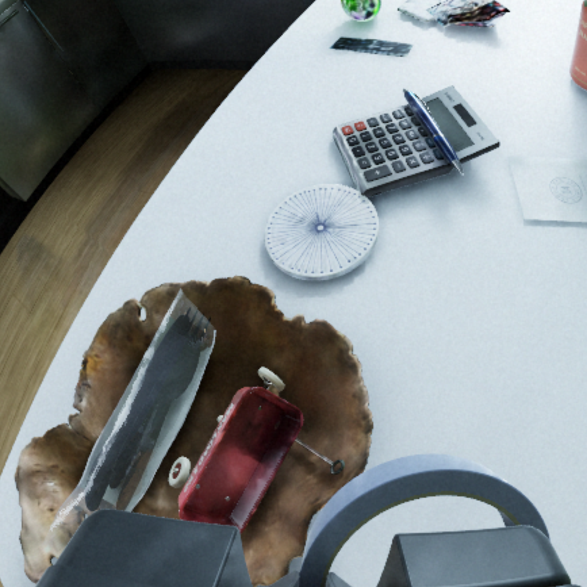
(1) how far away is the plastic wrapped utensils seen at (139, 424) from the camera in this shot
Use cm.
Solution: 27 centimeters
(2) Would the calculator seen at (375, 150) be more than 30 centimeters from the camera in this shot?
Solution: yep
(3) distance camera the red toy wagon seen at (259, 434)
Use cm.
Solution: 27 centimeters
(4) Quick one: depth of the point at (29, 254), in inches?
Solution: 66 inches
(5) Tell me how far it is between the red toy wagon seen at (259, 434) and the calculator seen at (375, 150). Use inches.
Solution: 11 inches
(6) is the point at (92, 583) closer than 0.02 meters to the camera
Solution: nope
